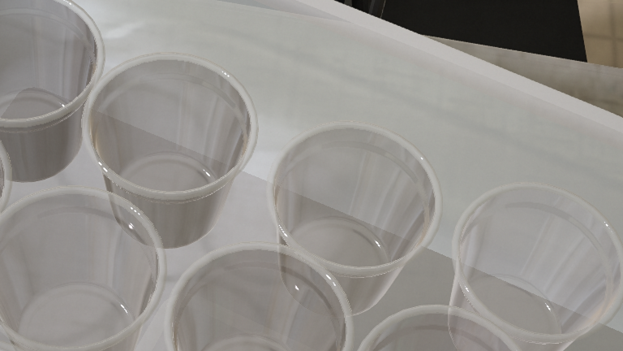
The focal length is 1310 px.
Could you estimate how far pixel (573, 31) is from the camera? Report lengths in inches.
=> 41.9 inches
What's the camera depth reading for pixel (487, 22)? Report lengths in inches.
=> 41.7 inches
Does the clear cup at (182, 162) lie beyond 20 inches of the camera?
=> No
Now find how far the clear cup at (182, 162) is from pixel (536, 27). Report lengths in inches.
=> 28.8 inches
